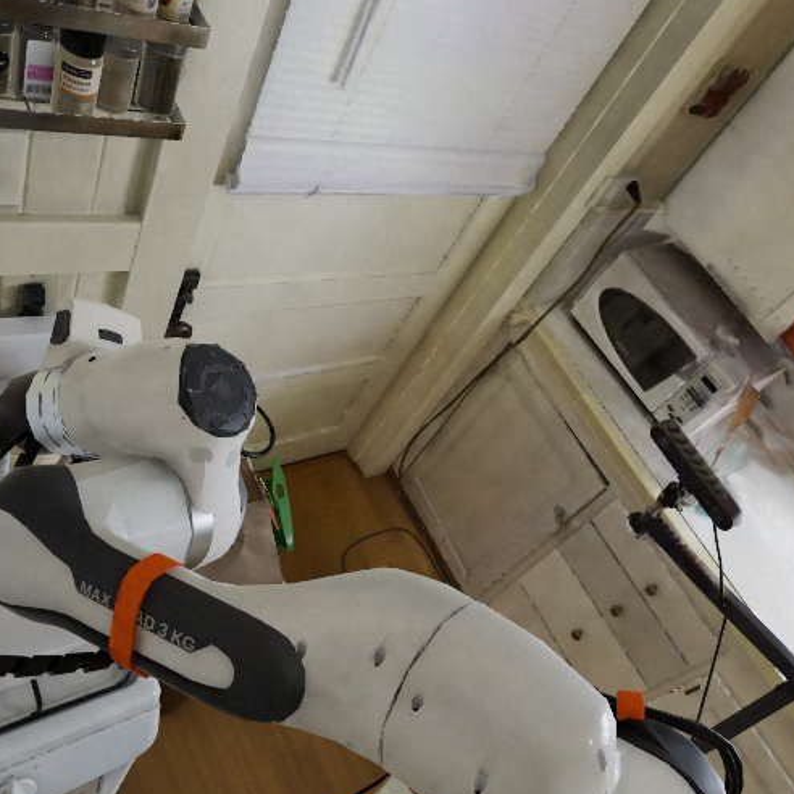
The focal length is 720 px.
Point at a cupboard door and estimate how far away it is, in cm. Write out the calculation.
Position in the image: (488, 457)
Edges: (447, 420), (545, 537)
Apparent span = √((545 − 447)² + (537 − 420)²) = 153 px
True span ≈ 48.6 cm
Depth = focal length × true span ÷ apparent span = 720 × 48.6 ÷ 153 = 228.7 cm
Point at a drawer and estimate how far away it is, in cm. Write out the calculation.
Position in the image: (646, 656)
Edges: (574, 534), (670, 677)
Apparent span = √((670 − 574)² + (677 − 534)²) = 172 px
True span ≈ 43.1 cm
Depth = focal length × true span ÷ apparent span = 720 × 43.1 ÷ 172 = 180.4 cm
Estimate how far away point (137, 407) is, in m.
0.500
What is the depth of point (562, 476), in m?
1.985
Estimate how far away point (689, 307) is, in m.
1.857
